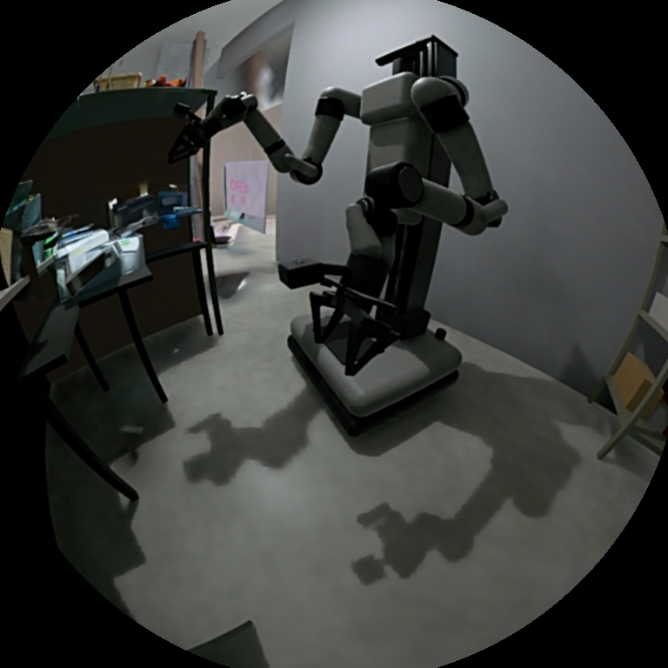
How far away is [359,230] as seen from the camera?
275mm

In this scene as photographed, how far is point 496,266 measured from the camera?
38.83 inches

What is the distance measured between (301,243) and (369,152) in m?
1.380

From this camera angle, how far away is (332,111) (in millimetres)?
478

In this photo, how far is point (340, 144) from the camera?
124.9cm

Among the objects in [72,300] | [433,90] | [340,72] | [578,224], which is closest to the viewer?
[433,90]

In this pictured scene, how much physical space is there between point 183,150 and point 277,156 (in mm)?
262

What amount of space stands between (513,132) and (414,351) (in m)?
1.176

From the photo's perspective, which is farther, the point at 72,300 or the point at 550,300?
the point at 550,300

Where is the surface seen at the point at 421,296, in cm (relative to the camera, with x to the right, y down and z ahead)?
(28.8, -12.5, 75.2)

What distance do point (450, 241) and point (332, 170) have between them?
92.3cm

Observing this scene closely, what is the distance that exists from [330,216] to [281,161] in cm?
107.6

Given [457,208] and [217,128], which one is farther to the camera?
[217,128]

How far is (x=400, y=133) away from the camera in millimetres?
415

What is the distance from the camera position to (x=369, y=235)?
27.4 centimetres

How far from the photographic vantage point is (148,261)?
0.626 meters

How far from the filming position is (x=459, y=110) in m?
0.256

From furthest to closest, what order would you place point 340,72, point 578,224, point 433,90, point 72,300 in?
point 340,72 > point 578,224 > point 72,300 > point 433,90

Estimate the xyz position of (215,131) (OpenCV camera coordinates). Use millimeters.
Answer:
(-287, -489, 386)

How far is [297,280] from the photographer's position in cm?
24.4

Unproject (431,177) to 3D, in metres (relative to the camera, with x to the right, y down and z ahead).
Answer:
(0.269, -0.429, 0.528)

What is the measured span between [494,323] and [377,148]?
1053mm

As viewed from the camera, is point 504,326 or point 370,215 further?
point 504,326
